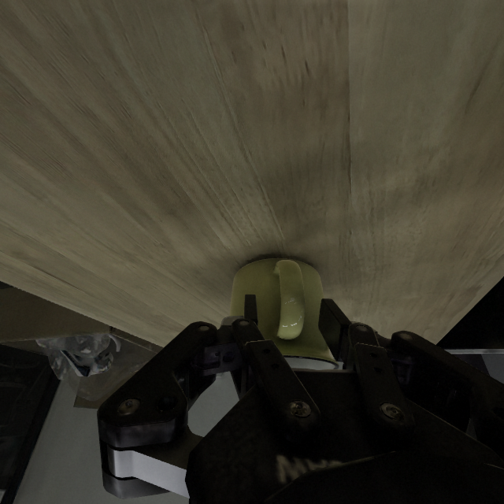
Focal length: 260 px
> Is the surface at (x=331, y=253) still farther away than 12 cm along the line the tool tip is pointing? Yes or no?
no
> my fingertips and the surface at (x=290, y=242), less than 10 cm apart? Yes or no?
yes
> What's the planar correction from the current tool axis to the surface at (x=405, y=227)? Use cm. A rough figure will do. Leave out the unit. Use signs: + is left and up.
-9, +5
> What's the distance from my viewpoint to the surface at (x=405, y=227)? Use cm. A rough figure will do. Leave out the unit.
20
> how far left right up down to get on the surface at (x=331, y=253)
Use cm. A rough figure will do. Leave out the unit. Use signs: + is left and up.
-5, +2
